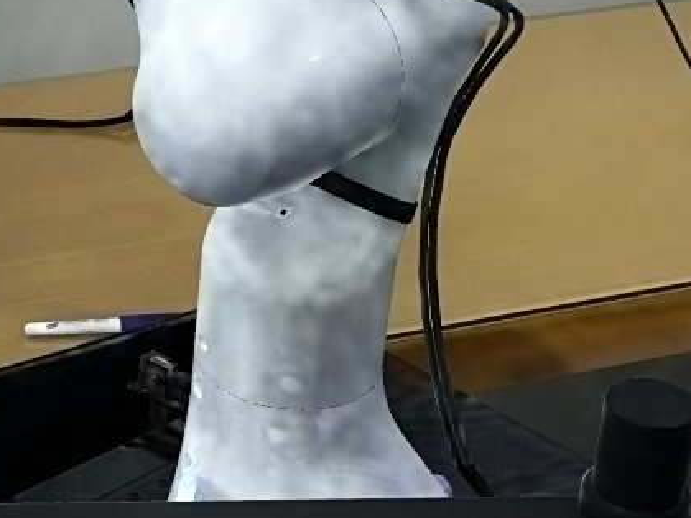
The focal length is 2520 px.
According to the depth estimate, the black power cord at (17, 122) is 2.36 m from the camera.
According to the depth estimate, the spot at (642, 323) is 2.20 m from the camera.
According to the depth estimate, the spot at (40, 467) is 1.80 m from the camera.
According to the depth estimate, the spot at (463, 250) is 2.22 m from the camera.
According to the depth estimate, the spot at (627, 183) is 2.36 m from the camera.
